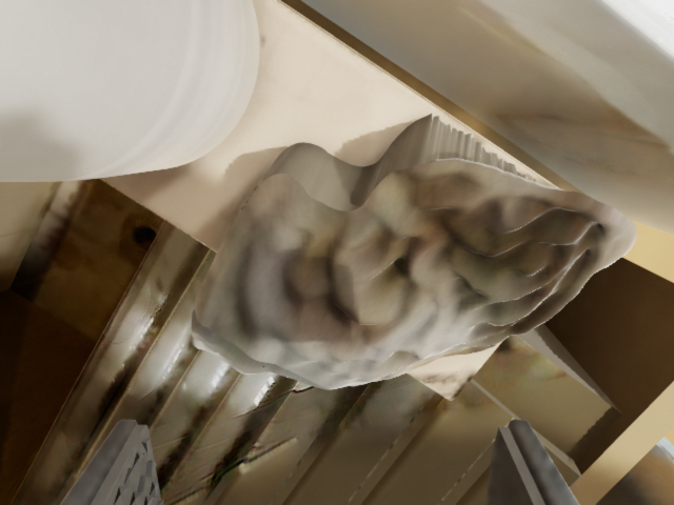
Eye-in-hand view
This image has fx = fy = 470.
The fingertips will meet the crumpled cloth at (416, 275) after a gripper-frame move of 0.030m right, 0.016m up and 0.067m forward.
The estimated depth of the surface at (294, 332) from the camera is 0.157m.
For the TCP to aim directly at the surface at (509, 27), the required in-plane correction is 0.087m right and 0.099m up.
